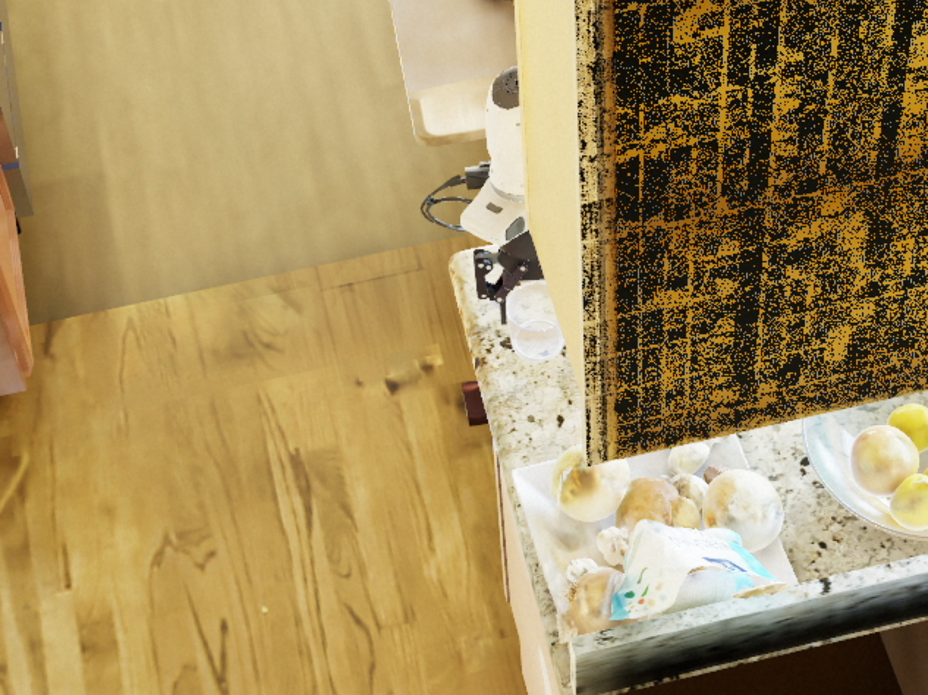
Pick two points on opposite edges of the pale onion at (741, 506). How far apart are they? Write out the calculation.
True span ≈ 9.4 cm
Opposite edges: (708, 488), (781, 528)
Span in pixels = sqrt((781 - 708)^2 + (528 - 488)^2) = 83 px
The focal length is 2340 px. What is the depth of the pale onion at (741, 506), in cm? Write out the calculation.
Depth = focal length * true span / span in pixels = 2340 * 9.4 / 83 = 265.0 cm
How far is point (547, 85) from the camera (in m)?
2.097
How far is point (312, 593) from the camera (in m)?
3.730
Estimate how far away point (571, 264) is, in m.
2.181
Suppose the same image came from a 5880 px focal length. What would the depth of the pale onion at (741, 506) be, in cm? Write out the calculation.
Depth = focal length * true span / span in pixels = 5880 * 9.4 / 83 = 665.9 cm
